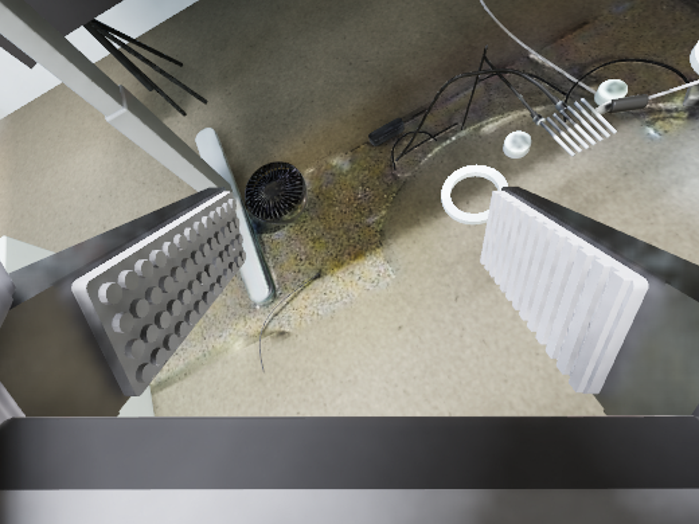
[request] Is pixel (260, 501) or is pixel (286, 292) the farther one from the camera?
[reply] pixel (286, 292)
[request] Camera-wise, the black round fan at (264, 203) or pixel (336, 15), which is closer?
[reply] black round fan at (264, 203)
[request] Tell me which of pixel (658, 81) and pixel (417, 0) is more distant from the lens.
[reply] pixel (417, 0)
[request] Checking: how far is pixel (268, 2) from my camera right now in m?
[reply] 1.348
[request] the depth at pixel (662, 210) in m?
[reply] 0.681
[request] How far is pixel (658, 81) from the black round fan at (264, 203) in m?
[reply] 1.047
